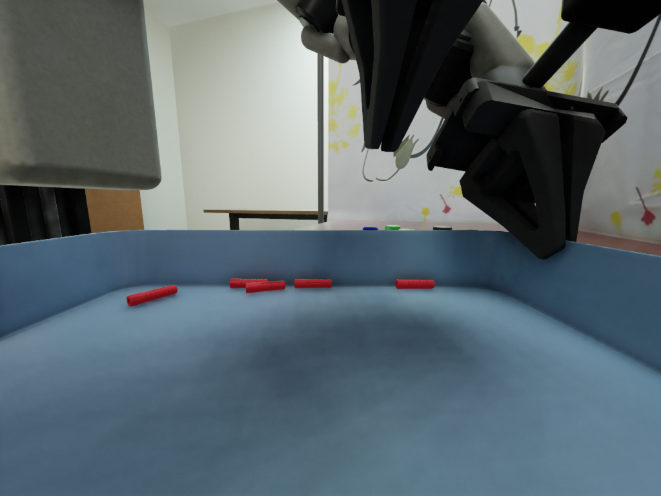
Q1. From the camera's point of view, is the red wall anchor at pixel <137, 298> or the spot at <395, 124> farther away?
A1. the red wall anchor at pixel <137, 298>

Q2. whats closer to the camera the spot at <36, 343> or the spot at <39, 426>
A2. the spot at <39, 426>

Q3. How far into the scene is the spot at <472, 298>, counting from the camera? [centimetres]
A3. approx. 16.0 centimeters

